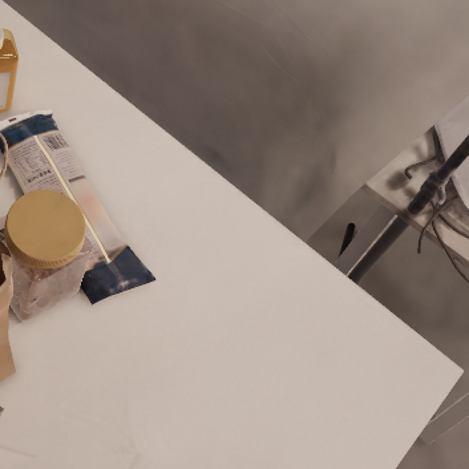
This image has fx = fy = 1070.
Ignore everything else; how wide is the clear jar seen at (35, 239)?
Answer:
0.09 m.
How far away does the clear jar seen at (35, 239) sit from the point where this was shot?
Answer:
1.22 m.
